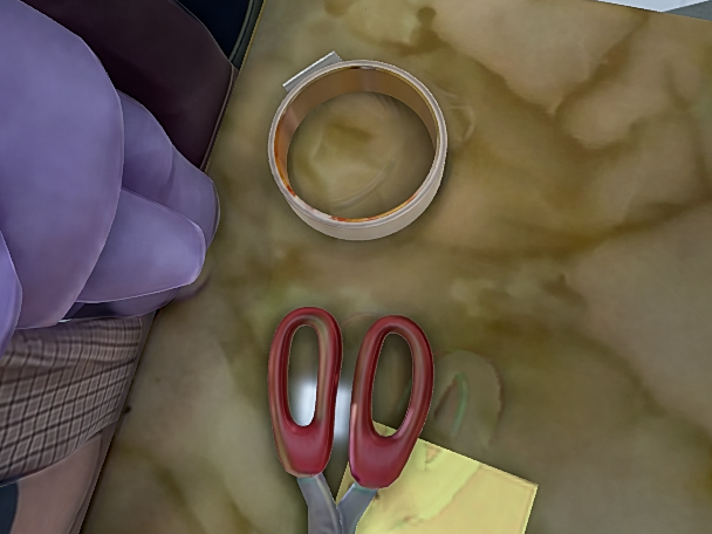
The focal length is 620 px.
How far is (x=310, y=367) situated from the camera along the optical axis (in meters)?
0.302

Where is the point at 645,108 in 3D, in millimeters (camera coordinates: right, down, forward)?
(144, -79, 313)

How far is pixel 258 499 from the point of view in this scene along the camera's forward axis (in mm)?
293

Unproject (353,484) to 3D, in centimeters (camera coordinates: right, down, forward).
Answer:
(-0.2, 9.9, 28.5)

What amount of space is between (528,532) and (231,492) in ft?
0.448

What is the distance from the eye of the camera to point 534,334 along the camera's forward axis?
0.974 feet

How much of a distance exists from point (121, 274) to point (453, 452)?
0.170 m

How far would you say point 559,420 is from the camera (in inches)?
11.37

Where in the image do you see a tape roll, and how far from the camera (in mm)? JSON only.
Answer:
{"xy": [295, 108], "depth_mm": 310}

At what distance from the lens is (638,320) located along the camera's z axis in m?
0.294

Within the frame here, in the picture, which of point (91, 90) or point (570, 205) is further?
point (570, 205)

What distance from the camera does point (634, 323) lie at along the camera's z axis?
294 millimetres

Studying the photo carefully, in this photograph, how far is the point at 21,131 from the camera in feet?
0.501

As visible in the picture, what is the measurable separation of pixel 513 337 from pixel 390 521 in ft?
0.333

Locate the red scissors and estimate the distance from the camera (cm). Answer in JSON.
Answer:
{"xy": [314, 447], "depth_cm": 28.4}

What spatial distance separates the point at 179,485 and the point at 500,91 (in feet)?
0.830

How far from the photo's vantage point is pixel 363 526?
285 mm

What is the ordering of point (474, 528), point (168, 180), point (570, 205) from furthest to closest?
point (570, 205)
point (474, 528)
point (168, 180)

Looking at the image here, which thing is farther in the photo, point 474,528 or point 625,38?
point 625,38
